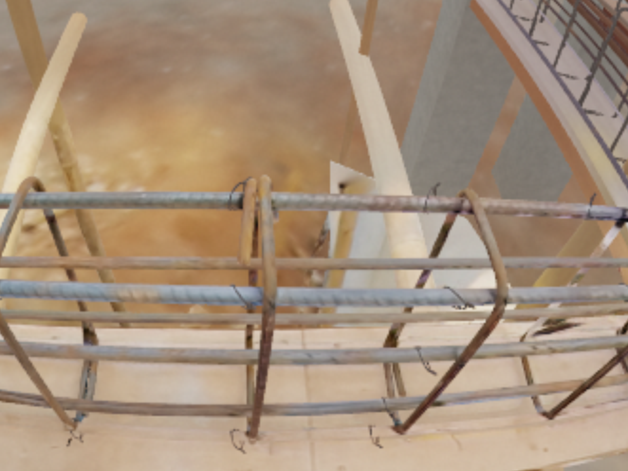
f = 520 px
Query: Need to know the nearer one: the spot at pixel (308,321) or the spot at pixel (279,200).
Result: spot at pixel (279,200)
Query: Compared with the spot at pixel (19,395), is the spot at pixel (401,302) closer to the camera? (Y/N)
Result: Y
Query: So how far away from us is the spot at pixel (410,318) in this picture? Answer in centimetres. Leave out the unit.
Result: 48.0
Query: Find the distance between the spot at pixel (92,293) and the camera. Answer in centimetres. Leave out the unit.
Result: 28.1
